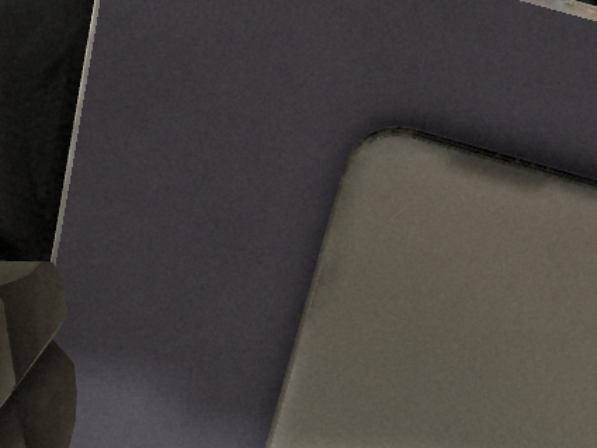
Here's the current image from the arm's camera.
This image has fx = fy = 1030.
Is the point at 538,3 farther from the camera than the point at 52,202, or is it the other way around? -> The point at 52,202.
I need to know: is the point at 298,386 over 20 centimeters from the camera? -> No.
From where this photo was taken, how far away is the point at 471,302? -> ~13.2 centimeters.
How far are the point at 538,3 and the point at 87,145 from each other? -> ~5.9 centimeters.
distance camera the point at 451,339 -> ~13.4 centimeters.
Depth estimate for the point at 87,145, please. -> ~13.4 centimeters.
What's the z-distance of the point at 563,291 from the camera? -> ~12.9 centimeters.
